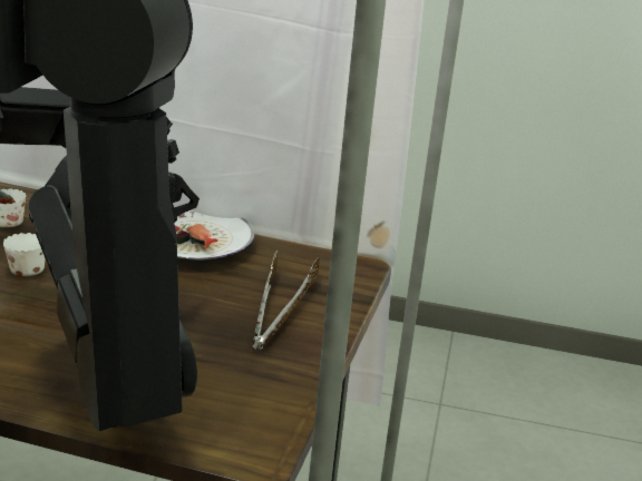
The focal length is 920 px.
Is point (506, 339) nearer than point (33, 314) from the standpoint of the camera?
No

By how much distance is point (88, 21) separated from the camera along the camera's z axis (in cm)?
80.9

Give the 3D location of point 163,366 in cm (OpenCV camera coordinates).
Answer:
(-16.2, 13.0, 95.4)

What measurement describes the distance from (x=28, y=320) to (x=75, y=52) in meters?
0.561

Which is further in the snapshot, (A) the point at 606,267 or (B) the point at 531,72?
(A) the point at 606,267

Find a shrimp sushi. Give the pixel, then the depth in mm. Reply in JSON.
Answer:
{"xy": [194, 231], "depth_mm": 1487}

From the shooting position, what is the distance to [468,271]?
8.837ft

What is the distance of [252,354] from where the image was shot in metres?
1.243

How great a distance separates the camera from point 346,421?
2.337 metres

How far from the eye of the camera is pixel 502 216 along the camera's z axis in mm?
2600

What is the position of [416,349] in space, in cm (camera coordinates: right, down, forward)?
(27.8, 31.7, 267.2)

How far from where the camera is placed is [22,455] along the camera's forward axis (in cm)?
212.9

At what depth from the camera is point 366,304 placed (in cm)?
139.0

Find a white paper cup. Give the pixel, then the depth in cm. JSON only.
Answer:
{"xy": [0, 212], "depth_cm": 150.3}

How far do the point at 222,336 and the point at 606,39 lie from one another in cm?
151.8

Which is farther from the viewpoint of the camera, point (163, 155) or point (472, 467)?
point (472, 467)

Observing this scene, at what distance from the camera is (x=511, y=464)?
223.2 centimetres

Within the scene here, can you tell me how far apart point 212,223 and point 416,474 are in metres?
0.934

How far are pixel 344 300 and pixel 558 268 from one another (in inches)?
77.46
